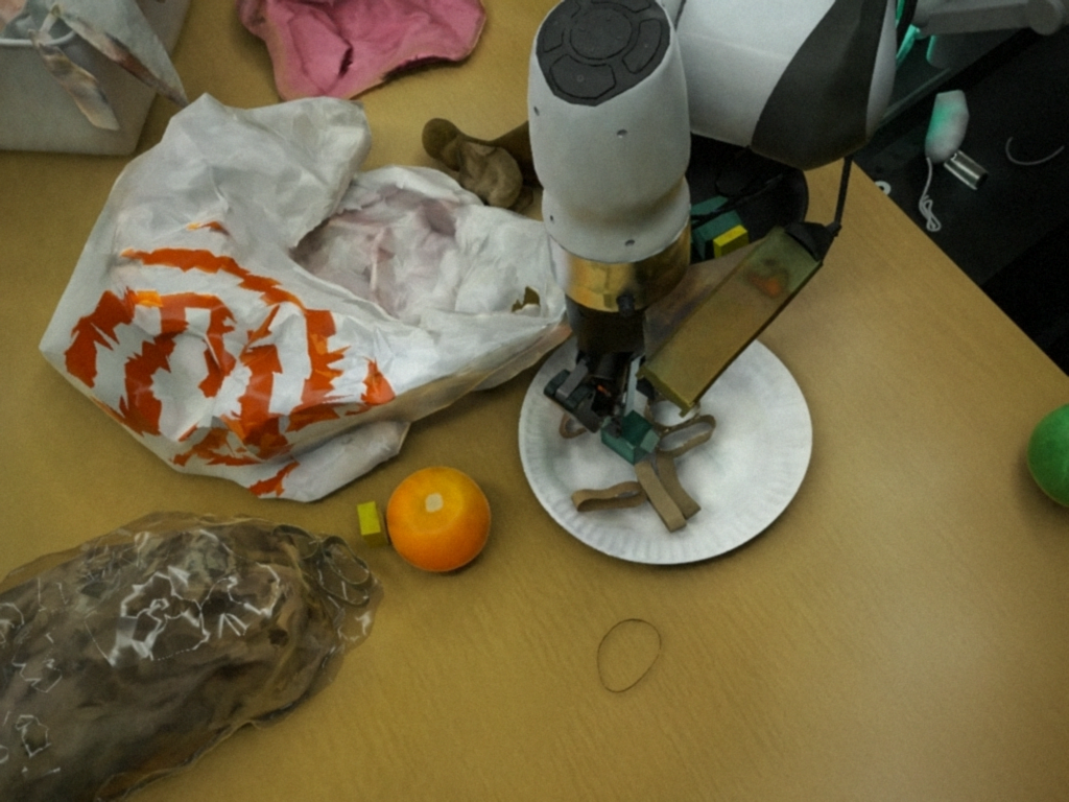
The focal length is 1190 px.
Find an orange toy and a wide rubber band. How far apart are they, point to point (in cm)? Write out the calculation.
Orange toy: at (447, 504), depth ≈ 85.4 cm
Wide rubber band: at (642, 468), depth ≈ 89.5 cm
Gap in the image plane ≈ 14.6 cm
Depth gap = 89.5 - 85.4 = 4.1 cm
Distance = √(gap in the image plane² + depth gap²) = √(14.6² + 4.1²) = 15.2 cm
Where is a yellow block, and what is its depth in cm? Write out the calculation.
Location: (372, 526)
Opposite edges: (367, 502), (376, 547)
Size in the image = √((376 - 367)² + (547 - 502)²) = 46 px
Actual size ≈ 3.5 cm
Depth = focal length × actual size / size in the image = 1190 × 3.5 / 46 = 90.5 cm
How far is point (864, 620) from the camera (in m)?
0.844
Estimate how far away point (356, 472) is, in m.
0.923
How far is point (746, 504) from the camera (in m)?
0.882
